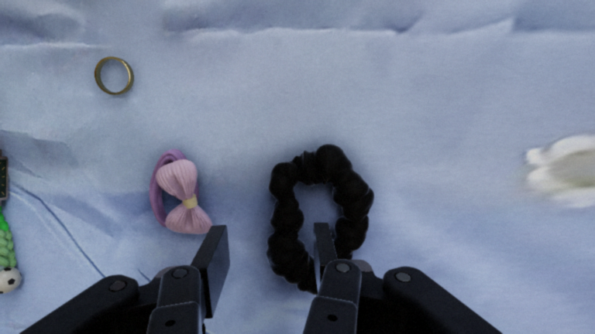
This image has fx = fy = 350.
**Tell me how far it is between the purple bow hair tie at 186,220 and the gold ring at 98,78.
A: 6.6in B: 4.1in C: 17.6in D: 10.8in**
B: 4.1in

**For the log: distance between the black scrunchie at 290,267 and pixel 25,205?
A: 7.1in B: 4.8in**
A: 7.1in

**What's the depth of the gold ring at 98,78 in this frame?
A: 3.5in B: 5.4in C: 13.1in D: 8.4in**
D: 8.4in

**How far is pixel 25,205 from where the picture was taken?
A: 16.9in B: 9.0in C: 31.7in D: 59.6in**
B: 9.0in

**Depth to the purple bow hair tie at 186,220, please.
A: 1.9in B: 0.9in C: 4.0in D: 8.4in**
D: 8.4in

